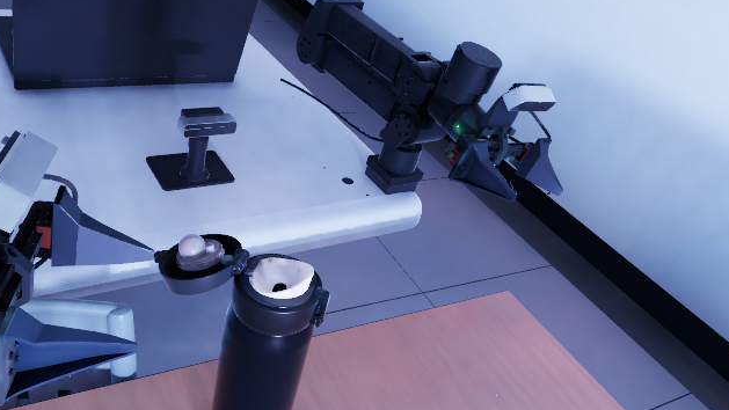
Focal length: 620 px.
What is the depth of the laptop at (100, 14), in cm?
96.3
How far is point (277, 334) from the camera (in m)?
0.425
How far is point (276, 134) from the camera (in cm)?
105.0
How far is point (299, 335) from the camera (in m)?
0.436
